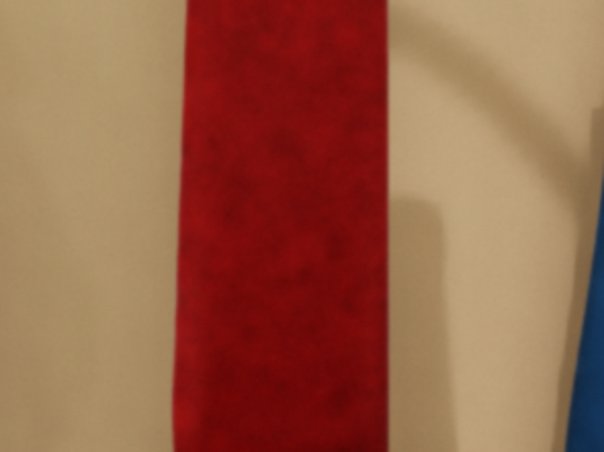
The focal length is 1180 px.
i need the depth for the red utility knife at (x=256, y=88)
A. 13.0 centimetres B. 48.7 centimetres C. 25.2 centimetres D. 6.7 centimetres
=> A.
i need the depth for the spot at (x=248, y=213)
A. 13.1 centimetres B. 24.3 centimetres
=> A.
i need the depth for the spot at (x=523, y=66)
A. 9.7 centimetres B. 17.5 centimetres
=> B.
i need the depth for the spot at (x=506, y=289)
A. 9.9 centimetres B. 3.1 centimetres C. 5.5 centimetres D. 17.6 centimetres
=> D.
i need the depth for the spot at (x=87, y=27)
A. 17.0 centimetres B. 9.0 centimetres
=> A.
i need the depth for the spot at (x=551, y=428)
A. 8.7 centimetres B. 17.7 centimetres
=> B.
